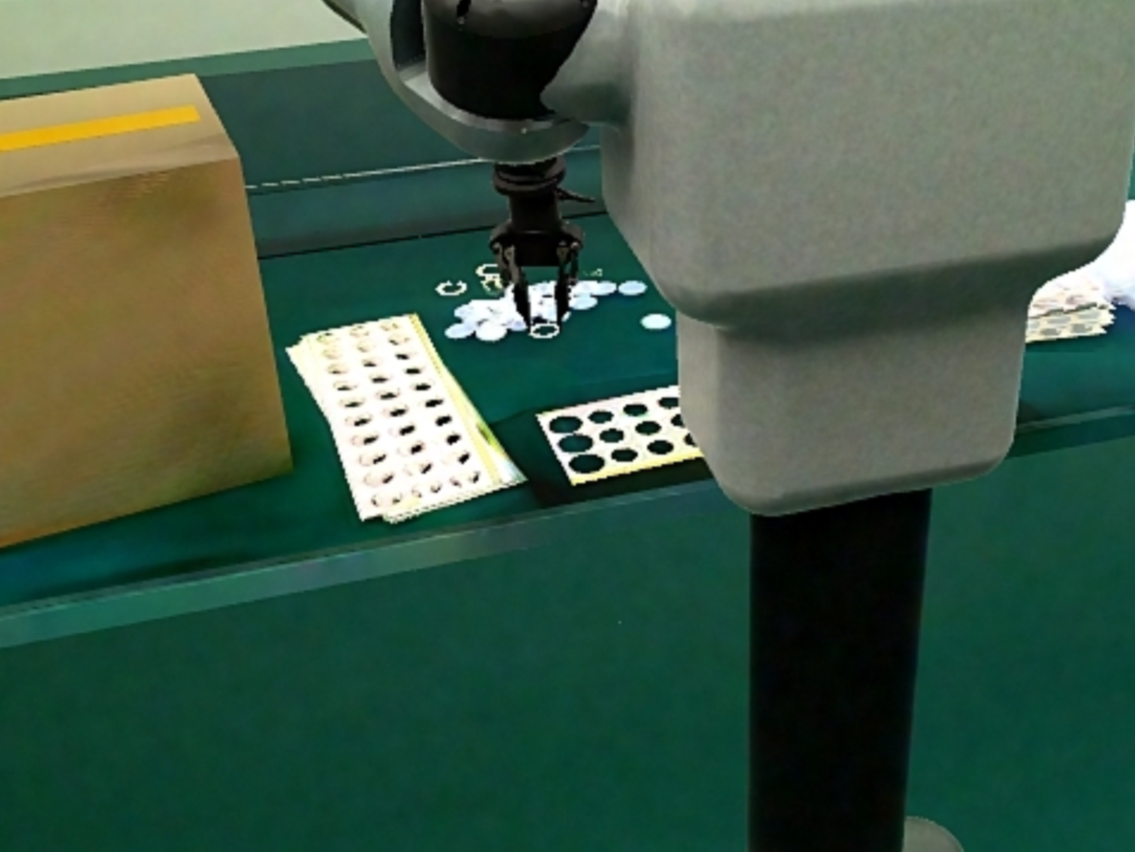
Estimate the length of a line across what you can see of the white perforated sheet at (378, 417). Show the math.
True span ≈ 12.5 cm
Edges: (333, 432), (457, 392)
Apparent span = √((457 − 333)² + (432 − 392)²) = 130 px
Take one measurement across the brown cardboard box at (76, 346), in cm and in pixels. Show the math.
True span ≈ 38.8 cm
Edges: (33, 96), (106, 520)
Apparent span = √((106 − 33)² + (520 − 96)²) = 430 px
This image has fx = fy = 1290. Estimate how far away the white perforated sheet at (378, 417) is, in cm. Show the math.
Distance = focal length × true span ÷ apparent span = 1290 × 12.5 ÷ 130 = 124.0 cm
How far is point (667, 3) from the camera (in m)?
0.669
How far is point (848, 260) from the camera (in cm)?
73.4
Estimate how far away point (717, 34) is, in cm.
66.1
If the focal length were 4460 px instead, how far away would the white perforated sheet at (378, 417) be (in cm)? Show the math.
Distance = focal length × true span ÷ apparent span = 4460 × 12.5 ÷ 130 = 428.8 cm
